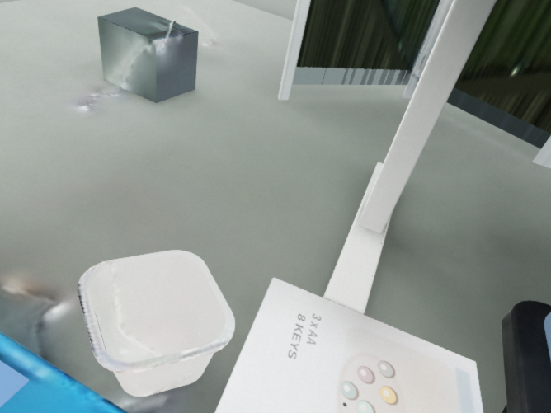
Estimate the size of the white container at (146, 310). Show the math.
Physical size ≈ 14.9 cm
Edge pixels: (89, 338), (226, 301)
Apparent size = √((226 - 89)² + (338 - 301)²) = 142 px
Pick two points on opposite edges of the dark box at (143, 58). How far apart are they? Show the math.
Physical size ≈ 22.0 cm
Edge pixels: (130, 92), (160, 16)
Apparent size = √((160 - 130)² + (92 - 16)²) = 82 px
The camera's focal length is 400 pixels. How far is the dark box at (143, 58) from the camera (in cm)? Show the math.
Depth = focal length · physical size / apparent size = 400 · 22.0 / 82 = 107.3 cm
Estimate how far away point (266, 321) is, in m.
0.403
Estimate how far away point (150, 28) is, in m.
0.994
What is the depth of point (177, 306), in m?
0.562
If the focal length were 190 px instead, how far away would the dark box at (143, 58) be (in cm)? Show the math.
Depth = focal length · physical size / apparent size = 190 · 22.0 / 82 = 51.0 cm
